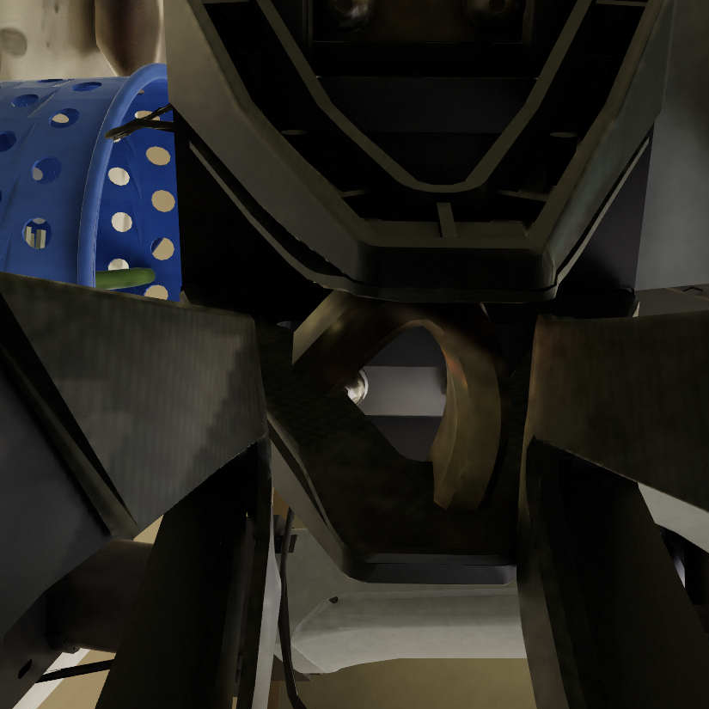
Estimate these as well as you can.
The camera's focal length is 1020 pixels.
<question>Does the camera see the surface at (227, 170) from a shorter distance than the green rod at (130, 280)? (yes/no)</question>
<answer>yes</answer>
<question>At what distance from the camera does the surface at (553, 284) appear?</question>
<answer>around 7.5 cm</answer>
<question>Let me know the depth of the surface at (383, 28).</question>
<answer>around 13.2 cm</answer>
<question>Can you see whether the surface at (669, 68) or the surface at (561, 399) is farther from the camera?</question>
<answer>the surface at (669, 68)</answer>
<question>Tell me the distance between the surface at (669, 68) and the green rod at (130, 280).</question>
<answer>around 35.5 cm</answer>
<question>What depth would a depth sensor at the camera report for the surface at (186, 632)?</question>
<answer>around 6.7 cm</answer>
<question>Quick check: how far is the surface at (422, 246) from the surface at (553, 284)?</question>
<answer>around 1.0 cm</answer>
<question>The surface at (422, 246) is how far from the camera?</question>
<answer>around 7.2 cm</answer>
